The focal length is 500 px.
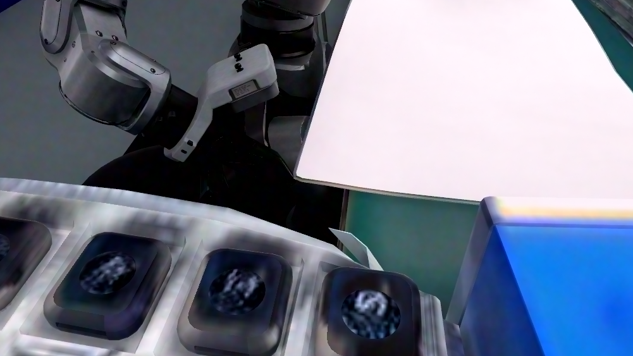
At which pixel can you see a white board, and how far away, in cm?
[456, 131], 45.0 cm

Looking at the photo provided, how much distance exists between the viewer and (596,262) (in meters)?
0.18

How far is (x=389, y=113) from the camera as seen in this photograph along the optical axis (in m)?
0.47

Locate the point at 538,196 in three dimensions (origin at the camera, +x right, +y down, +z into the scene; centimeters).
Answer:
(16.6, 1.4, 38.0)

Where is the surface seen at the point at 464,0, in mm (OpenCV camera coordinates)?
(209, -251, 712)

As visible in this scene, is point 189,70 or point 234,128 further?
point 189,70

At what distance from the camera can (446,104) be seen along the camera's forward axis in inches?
19.16

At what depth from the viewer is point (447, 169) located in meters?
0.41

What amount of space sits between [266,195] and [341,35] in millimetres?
225

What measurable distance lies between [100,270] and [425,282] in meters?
0.20

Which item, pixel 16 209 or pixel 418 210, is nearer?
pixel 16 209

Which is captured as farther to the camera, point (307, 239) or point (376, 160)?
point (376, 160)

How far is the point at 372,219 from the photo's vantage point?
366 mm

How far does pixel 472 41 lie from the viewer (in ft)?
1.98

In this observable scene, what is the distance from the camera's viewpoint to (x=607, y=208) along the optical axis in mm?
199

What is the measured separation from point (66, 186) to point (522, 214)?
0.734ft

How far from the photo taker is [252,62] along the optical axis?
381 mm

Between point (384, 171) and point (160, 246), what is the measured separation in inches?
8.90
